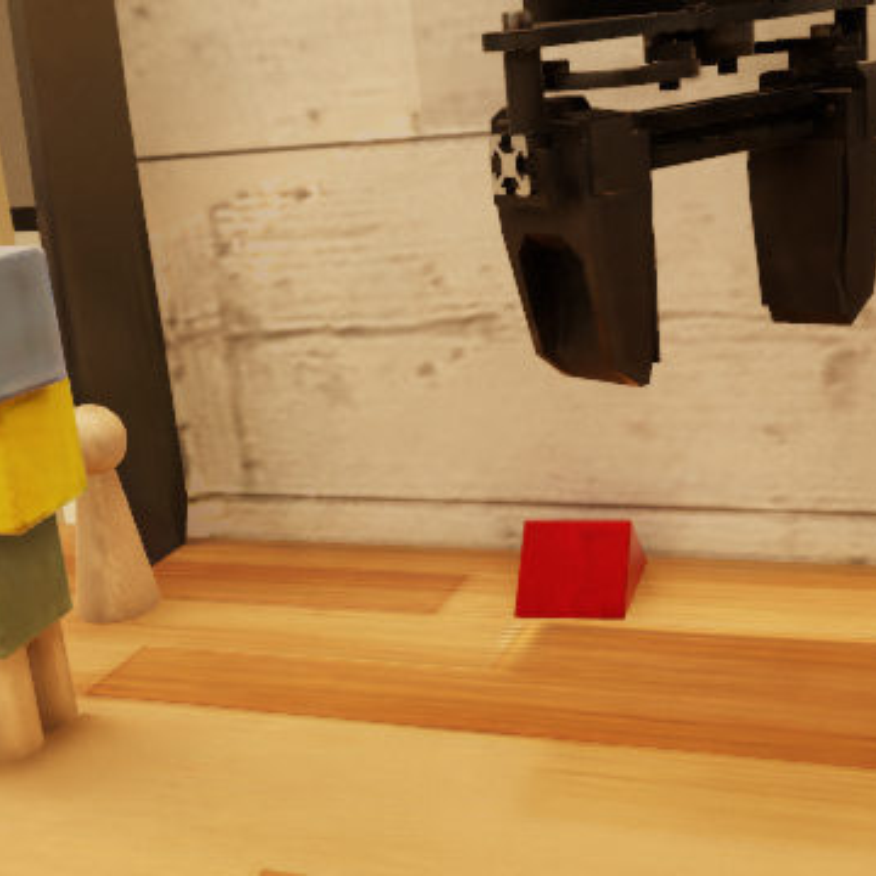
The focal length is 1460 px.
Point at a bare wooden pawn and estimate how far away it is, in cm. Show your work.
Location: (118, 560)
Edge pixels: (118, 418), (118, 622)
Size in the image = 622 - 418 = 204 px
Physical size: about 5.7 cm
Distance = focal length * physical size / size in the image = 1460 * 5.7 / 204 = 40.8 cm
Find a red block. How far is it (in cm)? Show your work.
Location: (594, 556)
Edge pixels: (518, 567), (644, 571)
Size in the image = sqrt((644 - 518)^2 + (571 - 567)^2) = 126 px
Physical size: about 3.6 cm
Distance = focal length * physical size / size in the image = 1460 * 3.6 / 126 = 41.7 cm
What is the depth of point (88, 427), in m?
0.398
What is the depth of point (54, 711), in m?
0.348
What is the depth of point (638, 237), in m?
0.262
